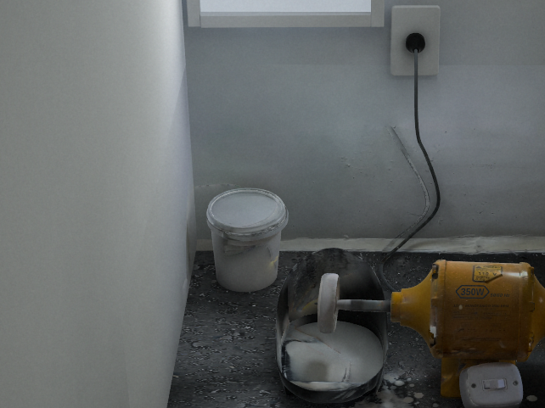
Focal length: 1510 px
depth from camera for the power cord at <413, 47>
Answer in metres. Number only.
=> 2.28
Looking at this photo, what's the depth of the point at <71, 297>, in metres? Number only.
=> 1.46
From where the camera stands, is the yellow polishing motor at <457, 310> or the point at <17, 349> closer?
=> point at <17, 349>
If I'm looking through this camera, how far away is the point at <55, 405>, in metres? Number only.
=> 1.39
